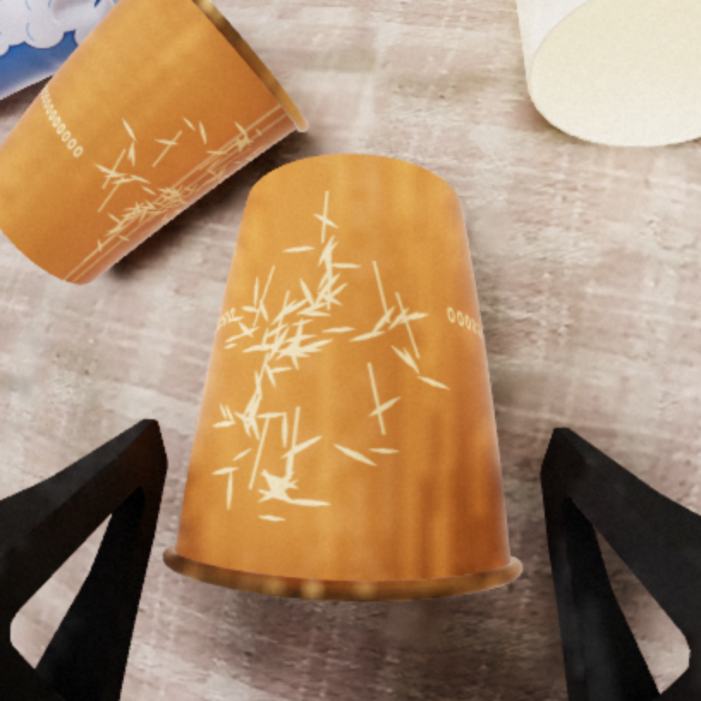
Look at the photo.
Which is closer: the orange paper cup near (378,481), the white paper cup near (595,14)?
Should be the orange paper cup.
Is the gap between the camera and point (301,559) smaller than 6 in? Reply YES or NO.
YES
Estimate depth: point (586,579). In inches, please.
Around 3.7 in.
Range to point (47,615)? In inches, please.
6.5 in.
